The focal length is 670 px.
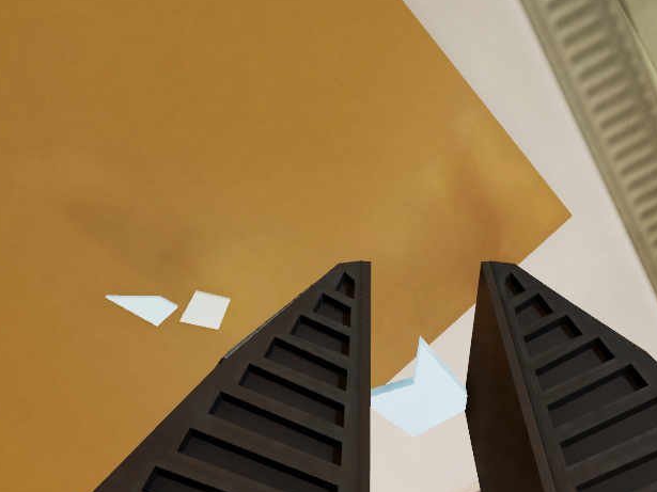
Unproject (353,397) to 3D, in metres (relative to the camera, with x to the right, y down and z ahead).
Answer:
(0.003, 0.016, 0.068)

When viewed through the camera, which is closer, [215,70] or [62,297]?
[215,70]

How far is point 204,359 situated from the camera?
239 millimetres

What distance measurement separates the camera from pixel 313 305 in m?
0.080

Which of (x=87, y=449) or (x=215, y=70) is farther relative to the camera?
(x=87, y=449)

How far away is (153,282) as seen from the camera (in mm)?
228

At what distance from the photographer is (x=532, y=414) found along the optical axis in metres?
0.066

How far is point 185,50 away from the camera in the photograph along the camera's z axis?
20.4cm

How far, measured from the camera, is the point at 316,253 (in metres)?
0.229

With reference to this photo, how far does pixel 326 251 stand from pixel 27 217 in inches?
3.80

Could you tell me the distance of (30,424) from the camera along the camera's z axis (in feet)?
0.793

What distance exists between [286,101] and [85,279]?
89 millimetres

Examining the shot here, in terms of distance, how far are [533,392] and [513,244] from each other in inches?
6.77

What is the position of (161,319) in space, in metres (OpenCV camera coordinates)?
(-0.057, 0.025, 0.230)

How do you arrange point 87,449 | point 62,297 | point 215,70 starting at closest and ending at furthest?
point 215,70 → point 62,297 → point 87,449

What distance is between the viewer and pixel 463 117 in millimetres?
217

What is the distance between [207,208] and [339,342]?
151 mm

